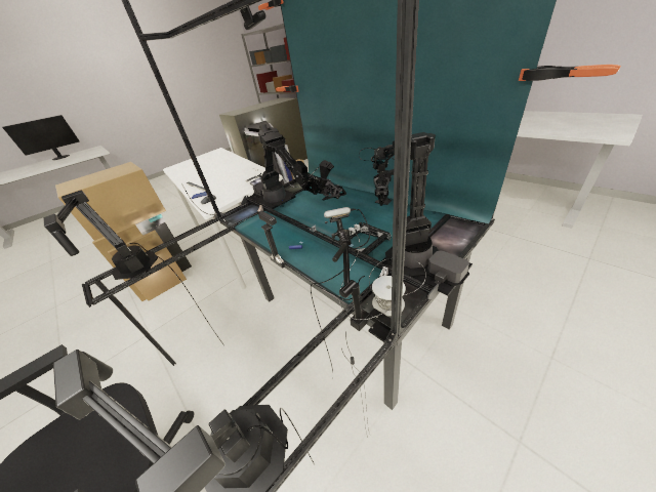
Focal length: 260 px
[request] Tell me the distance from the viewpoint to the surface at (424, 238). Use inches. Tell me briefly.
[reply] The depth at the surface at (424, 238) is 37.1 inches.
[request] i need the depth for the surface at (325, 209)
Use inches. Use a full sentence.
[reply] The camera is separated from the surface at (325, 209) by 57.0 inches.
[request] From this vantage point, how far off is the surface at (63, 422) in inches? Use a full sentence.
[reply] Seen from the camera, the surface at (63, 422) lies at a depth of 37.9 inches.
[request] What's the range from the camera to the surface at (399, 9) in inches? Use a full sentence.
[reply] Looking through the camera, the surface at (399, 9) is about 13.1 inches away.
[request] Depth to the surface at (338, 267), please. Use inches. Use a full sentence.
[reply] The surface at (338, 267) has a depth from the camera of 41.7 inches.
[request] distance camera the surface at (92, 432)
Use inches. Use a full sentence.
[reply] The surface at (92, 432) has a depth from the camera of 36.3 inches.
[request] From where this photo was taken, how far away is the surface at (446, 122) in inches? Use a full sentence.
[reply] The distance from the camera to the surface at (446, 122) is 42.4 inches.
